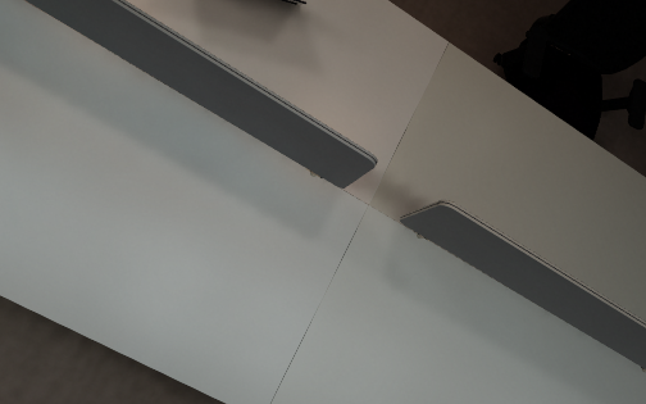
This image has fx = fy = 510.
Prompt: Guess how far point (376, 277) is from the lens.
(A) 3.4 meters (B) 1.6 meters
Response: (B) 1.6 meters

Prompt: Give me the depth of point (499, 113).
(A) 0.9 meters (B) 1.8 meters
Response: (B) 1.8 meters

Prompt: What is the distance between the camera and point (101, 382)?
(A) 1.3 meters (B) 2.0 meters
Response: (B) 2.0 meters

Prompt: Along the viewing direction, how far away is point (109, 50)?
(A) 1.5 meters (B) 0.8 meters
Response: (A) 1.5 meters

Prompt: Checking: how far is point (305, 103) from point (109, 50)?
(A) 0.2 meters (B) 0.6 meters (C) 0.1 meters (D) 0.4 meters
Response: (B) 0.6 meters

